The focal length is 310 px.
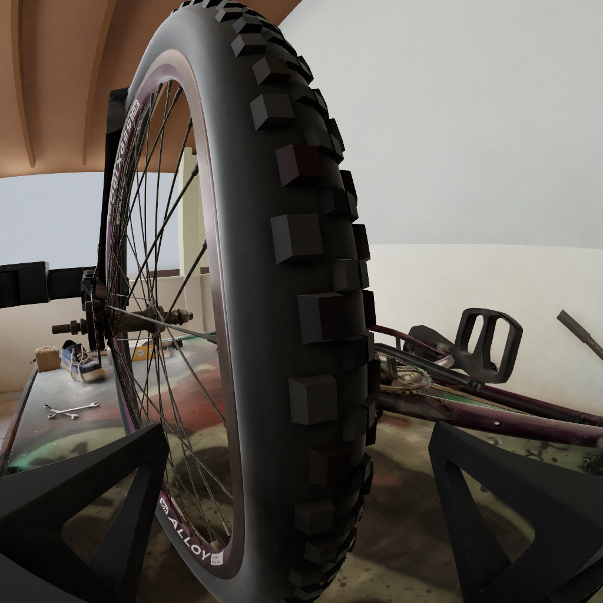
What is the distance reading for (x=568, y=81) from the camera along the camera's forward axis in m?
0.488

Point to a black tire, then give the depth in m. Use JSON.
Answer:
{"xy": [288, 261], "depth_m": 0.071}

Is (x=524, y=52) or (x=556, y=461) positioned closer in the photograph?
(x=556, y=461)

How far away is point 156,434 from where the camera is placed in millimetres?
94

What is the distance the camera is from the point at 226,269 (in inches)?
3.33

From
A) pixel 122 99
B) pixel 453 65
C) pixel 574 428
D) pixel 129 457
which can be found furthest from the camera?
pixel 453 65

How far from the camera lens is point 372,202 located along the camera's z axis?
1.194m

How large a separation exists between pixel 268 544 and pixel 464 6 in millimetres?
1447

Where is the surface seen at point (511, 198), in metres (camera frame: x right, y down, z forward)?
(0.638, -0.312, 0.748)

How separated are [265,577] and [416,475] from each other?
0.493 m

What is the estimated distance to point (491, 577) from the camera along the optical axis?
53 mm

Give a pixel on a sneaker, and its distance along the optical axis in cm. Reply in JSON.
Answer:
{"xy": [70, 360], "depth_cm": 88.2}

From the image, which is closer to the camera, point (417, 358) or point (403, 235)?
point (417, 358)

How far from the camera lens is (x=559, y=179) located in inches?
24.09

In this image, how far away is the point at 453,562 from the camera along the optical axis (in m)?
0.272

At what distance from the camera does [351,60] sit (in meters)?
1.134

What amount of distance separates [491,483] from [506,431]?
1.573ft

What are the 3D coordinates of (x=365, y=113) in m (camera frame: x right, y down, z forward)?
(0.276, -0.810, 1.141)

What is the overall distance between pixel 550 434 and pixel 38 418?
118.0 cm
